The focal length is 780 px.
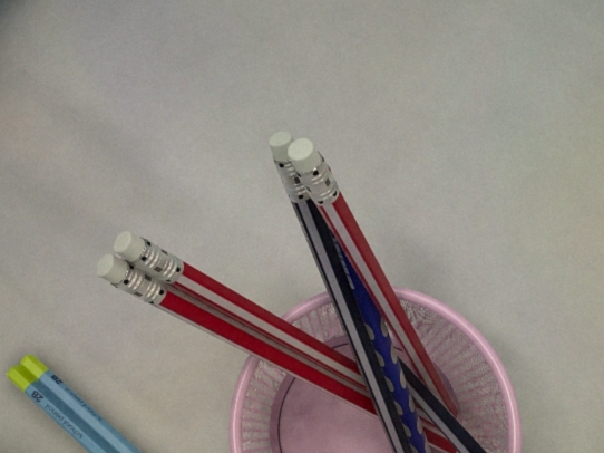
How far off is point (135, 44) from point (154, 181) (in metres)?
0.071

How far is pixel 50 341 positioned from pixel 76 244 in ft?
0.147

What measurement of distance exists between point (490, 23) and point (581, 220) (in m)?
0.102

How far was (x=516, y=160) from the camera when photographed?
35.6cm

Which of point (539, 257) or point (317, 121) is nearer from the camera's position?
point (539, 257)

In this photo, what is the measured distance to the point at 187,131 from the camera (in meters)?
0.368

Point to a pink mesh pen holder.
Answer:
[324, 449]

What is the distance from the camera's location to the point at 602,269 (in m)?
0.341

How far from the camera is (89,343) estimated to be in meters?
0.344

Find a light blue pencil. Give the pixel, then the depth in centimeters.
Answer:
(36,391), 33.3 centimeters

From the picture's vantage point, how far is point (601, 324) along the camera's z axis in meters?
0.335

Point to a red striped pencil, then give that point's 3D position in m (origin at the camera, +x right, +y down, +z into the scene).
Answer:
[323, 194], at (0.005, -0.008, 0.189)

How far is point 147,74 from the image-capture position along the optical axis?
37.6 cm

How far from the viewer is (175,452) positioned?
330 millimetres

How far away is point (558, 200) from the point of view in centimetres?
35.0

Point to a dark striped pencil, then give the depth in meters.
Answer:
(447, 425), 0.255 meters

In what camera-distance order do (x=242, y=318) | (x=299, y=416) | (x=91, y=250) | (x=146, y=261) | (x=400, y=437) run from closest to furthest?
(x=146, y=261), (x=242, y=318), (x=400, y=437), (x=299, y=416), (x=91, y=250)

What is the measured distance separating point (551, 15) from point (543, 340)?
154mm

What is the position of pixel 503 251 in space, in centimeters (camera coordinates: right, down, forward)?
(8.8, 1.1, 34.5)

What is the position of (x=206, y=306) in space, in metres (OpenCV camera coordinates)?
(-0.027, 0.022, 0.220)

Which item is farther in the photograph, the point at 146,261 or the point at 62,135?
the point at 62,135
